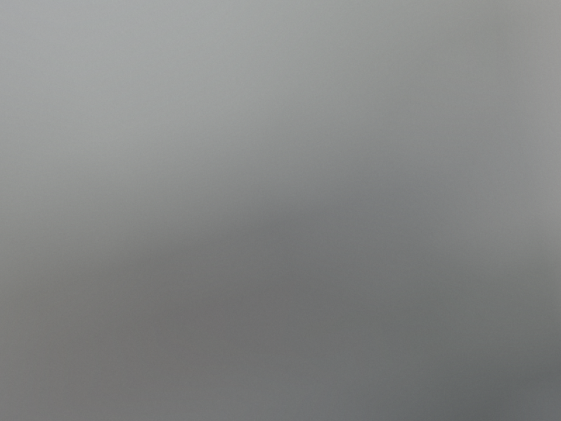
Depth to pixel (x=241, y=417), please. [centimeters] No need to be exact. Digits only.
60
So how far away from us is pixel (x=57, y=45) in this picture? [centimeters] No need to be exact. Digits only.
49
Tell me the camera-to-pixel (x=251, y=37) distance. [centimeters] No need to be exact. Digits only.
50
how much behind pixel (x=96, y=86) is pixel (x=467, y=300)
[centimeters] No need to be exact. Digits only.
8
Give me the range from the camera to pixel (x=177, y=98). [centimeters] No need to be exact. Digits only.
51
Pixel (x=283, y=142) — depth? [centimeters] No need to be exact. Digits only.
53
